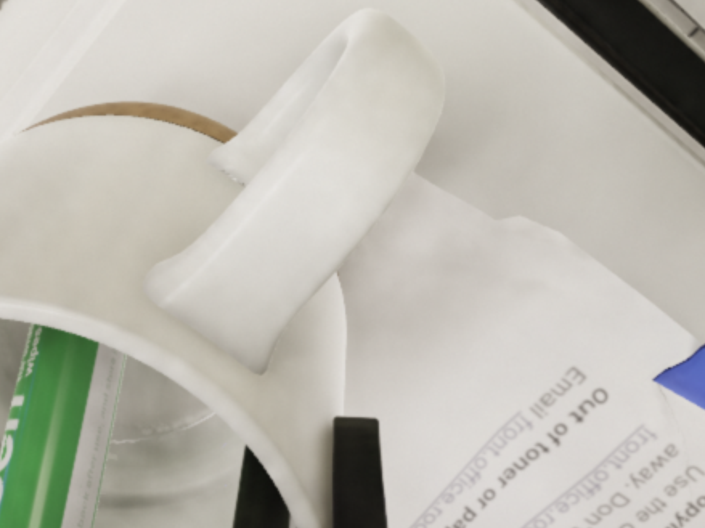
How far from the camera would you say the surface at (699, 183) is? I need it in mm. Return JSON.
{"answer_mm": 278}

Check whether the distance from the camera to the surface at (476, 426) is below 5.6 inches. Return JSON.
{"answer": false}

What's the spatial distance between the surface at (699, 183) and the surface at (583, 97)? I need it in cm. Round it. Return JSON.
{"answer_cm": 4}

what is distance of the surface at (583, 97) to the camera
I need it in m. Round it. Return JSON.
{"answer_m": 0.27}

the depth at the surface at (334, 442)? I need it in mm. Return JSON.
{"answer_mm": 170}

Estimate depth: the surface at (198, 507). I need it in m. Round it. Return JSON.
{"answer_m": 0.23}

